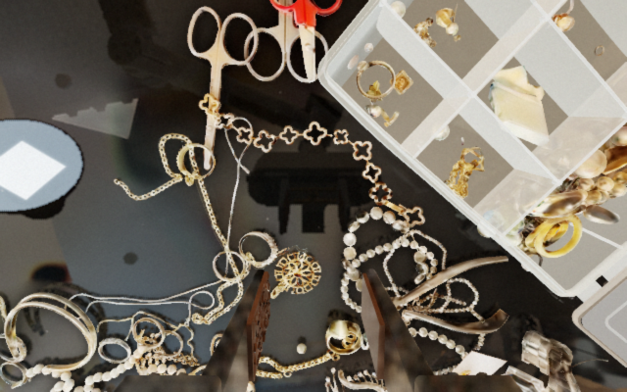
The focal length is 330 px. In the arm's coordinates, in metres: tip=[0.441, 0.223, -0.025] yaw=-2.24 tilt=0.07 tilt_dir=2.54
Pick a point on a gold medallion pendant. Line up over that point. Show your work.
Gold medallion pendant: at (298, 271)
Where the gripper would land: (314, 248)
Error right in the picture ≈ -0.012 m
Error up in the picture ≈ -0.017 m
Picture right, in the arm's axes = (cos(yaw), sin(yaw)) = (cos(-2.24), sin(-2.24)) = (-0.620, -0.784)
Picture up, in the arm's axes = (-sin(yaw), cos(yaw)) = (0.784, -0.620)
Move = error right * picture right + error up * picture up = -0.012 * (-0.620, -0.784) + (-0.017) * (0.784, -0.620) = (-0.006, 0.020) m
Goal = tip + move = (0.441, 0.223) + (-0.006, 0.020) = (0.435, 0.243) m
Distance to move = sqrt((-0.006)^2 + 0.020^2) = 0.021 m
Lined up before the move (within 0.02 m)? 0.021 >= 0.02, so no
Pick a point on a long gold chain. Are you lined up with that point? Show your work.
Long gold chain: at (173, 180)
Where the gripper would land: (314, 248)
Error right in the picture ≈ -0.092 m
Error up in the picture ≈ 0.048 m
Picture right, in the arm's axes = (cos(yaw), sin(yaw)) = (cos(-2.24), sin(-2.24)) = (-0.620, -0.784)
Picture up, in the arm's axes = (-sin(yaw), cos(yaw)) = (0.784, -0.620)
Move = error right * picture right + error up * picture up = -0.092 * (-0.620, -0.784) + 0.048 * (0.784, -0.620) = (0.095, 0.042) m
Goal = tip + move = (0.441, 0.223) + (0.095, 0.042) = (0.536, 0.265) m
Distance to move = sqrt(0.095^2 + 0.042^2) = 0.104 m
Lined up (within 0.02 m)? 0.104 >= 0.02, so no
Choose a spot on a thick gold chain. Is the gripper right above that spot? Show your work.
Thick gold chain: at (306, 365)
Where the gripper would land: (314, 248)
Error right in the picture ≈ -0.007 m
Error up in the picture ≈ -0.096 m
Picture right, in the arm's axes = (cos(yaw), sin(yaw)) = (cos(-2.24), sin(-2.24)) = (-0.620, -0.784)
Picture up, in the arm's axes = (-sin(yaw), cos(yaw)) = (0.784, -0.620)
Move = error right * picture right + error up * picture up = -0.007 * (-0.620, -0.784) + (-0.096) * (0.784, -0.620) = (-0.071, 0.065) m
Goal = tip + move = (0.441, 0.223) + (-0.071, 0.065) = (0.370, 0.288) m
Distance to move = sqrt((-0.071)^2 + 0.065^2) = 0.096 m
Lined up (within 0.02 m)? 0.096 >= 0.02, so no
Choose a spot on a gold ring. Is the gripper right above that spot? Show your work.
Gold ring: at (343, 330)
Where the gripper would land: (314, 248)
Error right in the picture ≈ 0.020 m
Error up in the picture ≈ -0.057 m
Picture right, in the arm's axes = (cos(yaw), sin(yaw)) = (cos(-2.24), sin(-2.24)) = (-0.620, -0.784)
Picture up, in the arm's axes = (-sin(yaw), cos(yaw)) = (0.784, -0.620)
Move = error right * picture right + error up * picture up = 0.020 * (-0.620, -0.784) + (-0.057) * (0.784, -0.620) = (-0.057, 0.020) m
Goal = tip + move = (0.441, 0.223) + (-0.057, 0.020) = (0.384, 0.243) m
Distance to move = sqrt((-0.057)^2 + 0.020^2) = 0.060 m
Lined up (within 0.02 m)? 0.060 >= 0.02, so no
